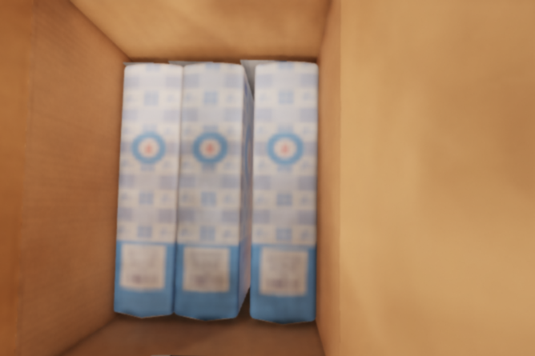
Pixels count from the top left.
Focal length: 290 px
1. How wide does the long checkered pack at 279,254 measure, in centimetres? A rough figure will do.
9
2. Need to know how long the long checkered pack at 279,254 is before moving on. Use centimetres. A rough figure will do.
35
